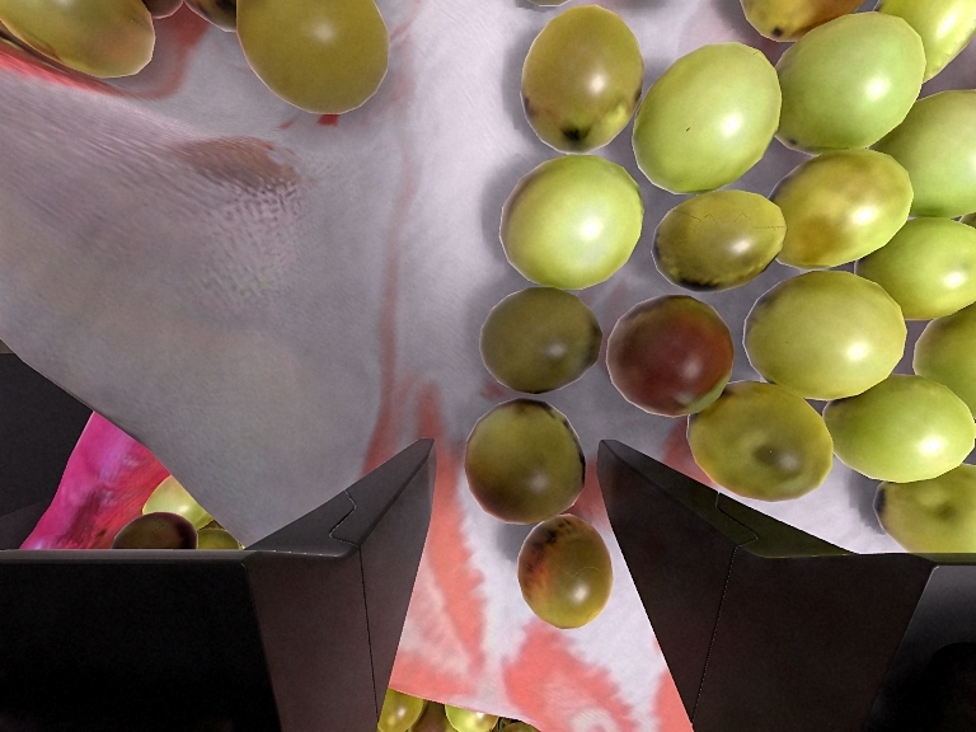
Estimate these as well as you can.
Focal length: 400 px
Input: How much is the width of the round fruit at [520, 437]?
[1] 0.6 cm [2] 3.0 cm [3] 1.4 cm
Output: [2] 3.0 cm
